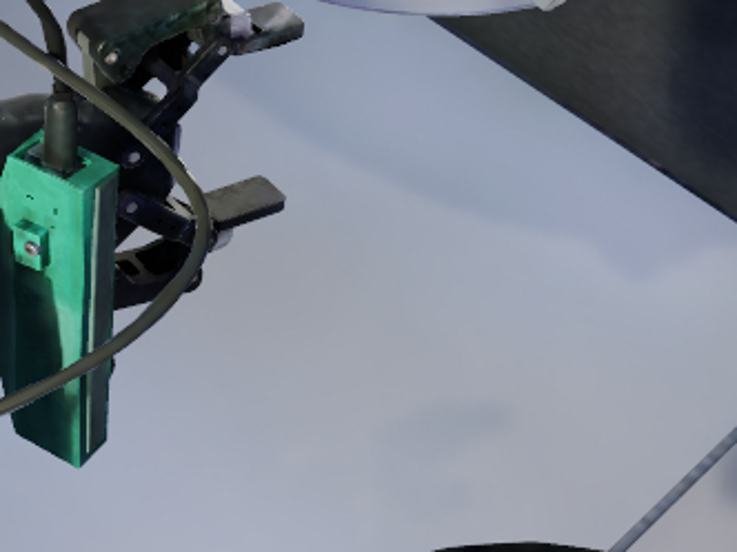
distance from the surface at x=520, y=510 to the surface at x=329, y=7? Answer: about 0.74 meters
I want to know how far the surface at x=718, y=313 is from the camera. Answer: about 2.06 meters
What is the depth value of the surface at x=269, y=499? Answer: about 1.74 meters
